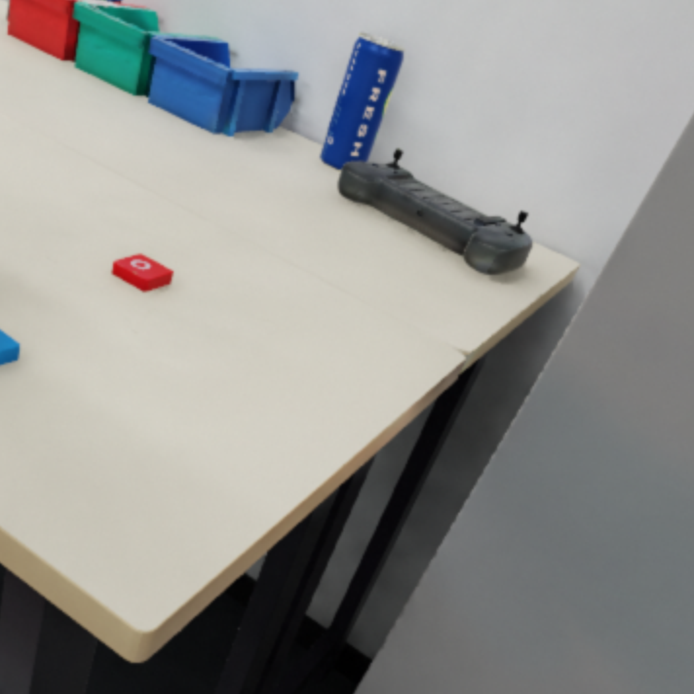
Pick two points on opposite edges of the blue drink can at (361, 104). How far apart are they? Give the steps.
Real span ≈ 5.9 cm
Edges: (337, 96), (385, 113)
Apparent span = √((385 − 337)² + (113 − 96)²) = 51 px
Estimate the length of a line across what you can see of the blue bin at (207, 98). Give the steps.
Real span ≈ 18.3 cm
Edges: (156, 60), (286, 116)
Apparent span = √((286 − 156)² + (116 − 60)²) = 142 px
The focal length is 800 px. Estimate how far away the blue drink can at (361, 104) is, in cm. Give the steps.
Depth = focal length × real span / apparent span = 800 × 5.9 / 51 = 92.5 cm
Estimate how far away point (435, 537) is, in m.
1.181
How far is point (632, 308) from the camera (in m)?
0.423
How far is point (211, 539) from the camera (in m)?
0.368
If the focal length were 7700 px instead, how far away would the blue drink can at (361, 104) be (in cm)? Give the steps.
Depth = focal length × real span / apparent span = 7700 × 5.9 / 51 = 890.8 cm
